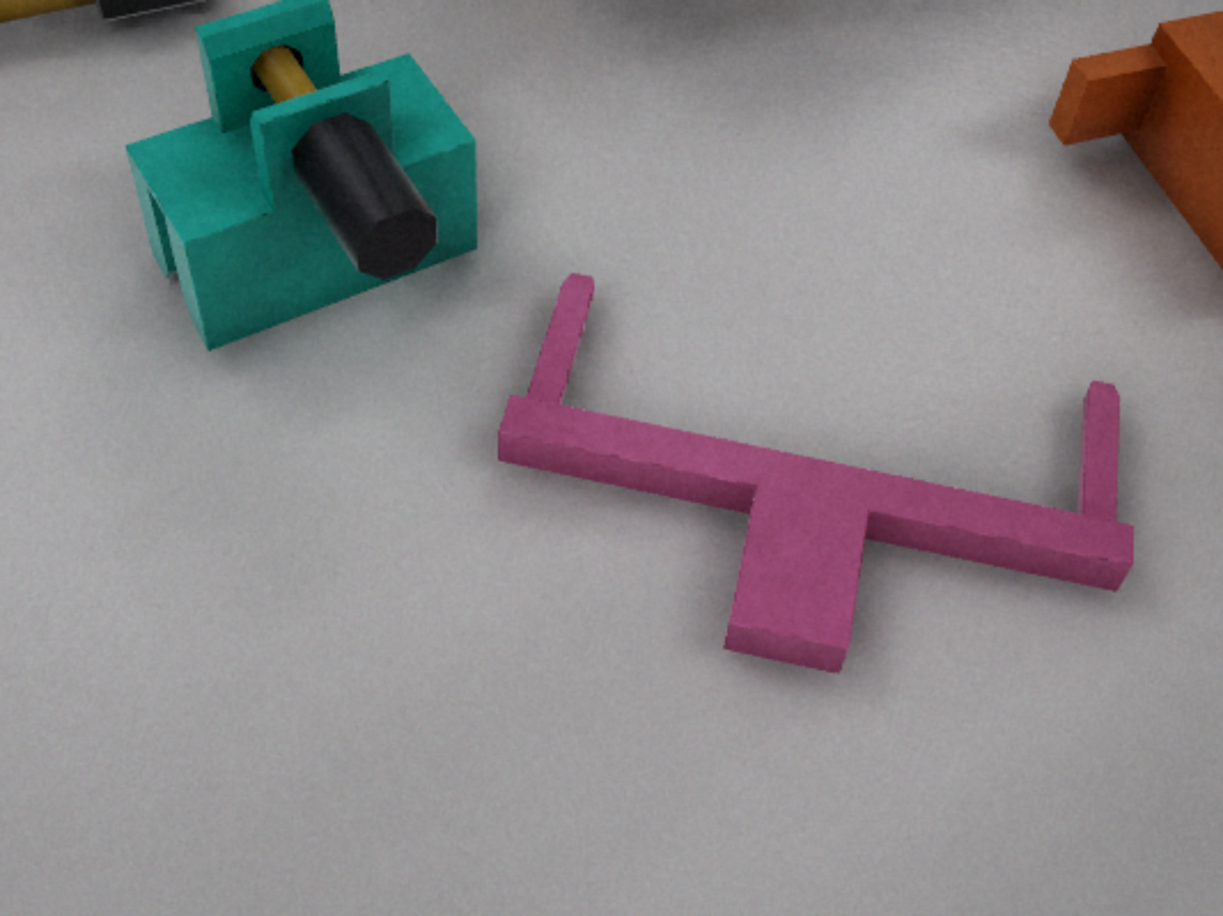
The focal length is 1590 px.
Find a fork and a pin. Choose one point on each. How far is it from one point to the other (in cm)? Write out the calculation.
Fork: at (788, 602), depth: about 29.0 cm
Pin: at (382, 214), depth: about 28.2 cm
Gap in the image plane: about 10.1 cm
Depth gap = 29.0 - 28.2 = 0.8 cm
Straight-line distance = sqrt(gap in the image plane^2 + depth gap^2) = sqrt(10.1^2 + 0.8^2) = 10.1 cm
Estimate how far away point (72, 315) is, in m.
0.327
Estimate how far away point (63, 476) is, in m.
0.304
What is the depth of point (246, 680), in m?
0.283
